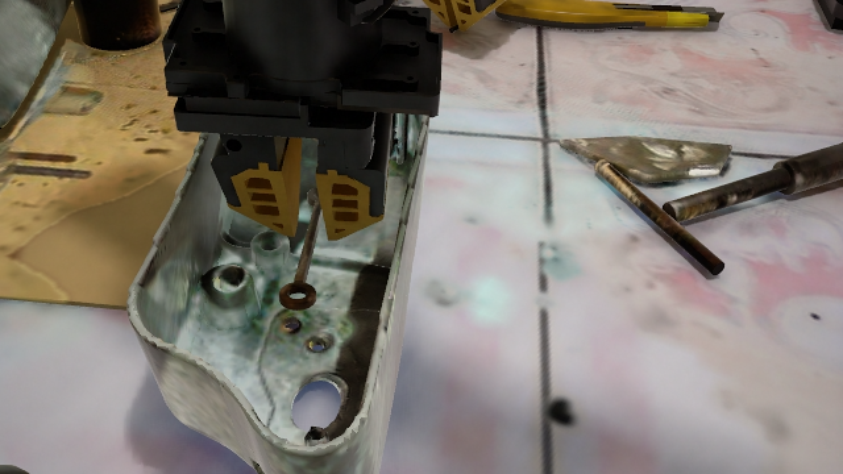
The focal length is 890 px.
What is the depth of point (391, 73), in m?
0.321
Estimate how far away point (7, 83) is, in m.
0.485
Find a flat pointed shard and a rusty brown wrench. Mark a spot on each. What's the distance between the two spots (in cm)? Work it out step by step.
Flat pointed shard: at (675, 158), depth ≈ 49.2 cm
Rusty brown wrench: at (297, 304), depth ≈ 37.2 cm
Gap across the image ≈ 20.6 cm
Depth gap = 49.2 - 37.2 = 12.0 cm
Distance = sqrt(gap across the image^2 + depth gap^2) = sqrt(20.6^2 + 12.0^2) = 23.8 cm
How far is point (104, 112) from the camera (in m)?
0.508
